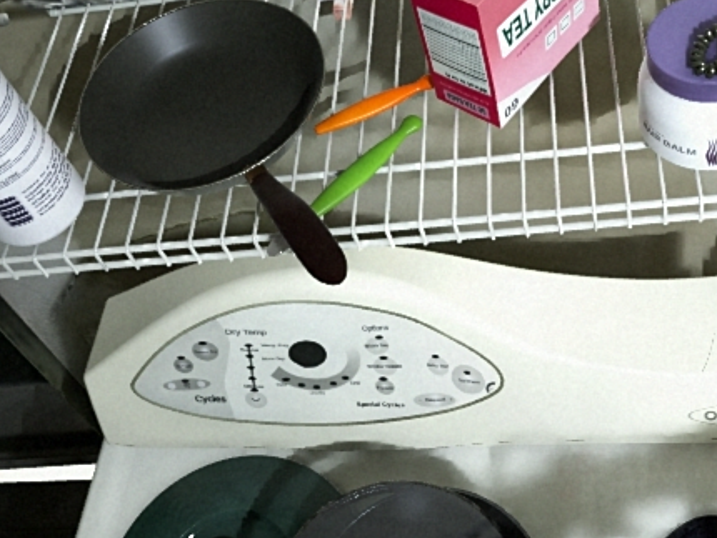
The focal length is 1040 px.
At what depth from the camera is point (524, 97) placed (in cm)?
79.5

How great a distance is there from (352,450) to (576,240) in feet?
1.486

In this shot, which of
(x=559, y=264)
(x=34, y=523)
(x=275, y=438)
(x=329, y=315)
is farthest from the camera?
(x=34, y=523)

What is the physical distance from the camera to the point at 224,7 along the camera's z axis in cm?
89.4

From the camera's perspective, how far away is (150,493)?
1.044 metres

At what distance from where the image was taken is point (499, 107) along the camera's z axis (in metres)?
0.771

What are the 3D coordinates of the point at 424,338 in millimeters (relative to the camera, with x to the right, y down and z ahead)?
(60, 63, 940)

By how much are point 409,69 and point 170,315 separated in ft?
1.144

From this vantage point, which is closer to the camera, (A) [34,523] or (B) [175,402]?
(B) [175,402]

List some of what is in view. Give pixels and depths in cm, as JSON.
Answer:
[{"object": "black frying pan", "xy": [194, 97], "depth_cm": 88.6}]

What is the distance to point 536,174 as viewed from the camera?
1.201 m

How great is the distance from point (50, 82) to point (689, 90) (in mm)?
723

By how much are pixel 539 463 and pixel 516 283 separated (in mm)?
168

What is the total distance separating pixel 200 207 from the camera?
51.20 inches

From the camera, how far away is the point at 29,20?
1.063 metres

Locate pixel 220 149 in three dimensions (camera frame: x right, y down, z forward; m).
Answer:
(-0.110, -0.097, 0.846)

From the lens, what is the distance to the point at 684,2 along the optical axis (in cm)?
70.2

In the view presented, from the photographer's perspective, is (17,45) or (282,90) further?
(17,45)
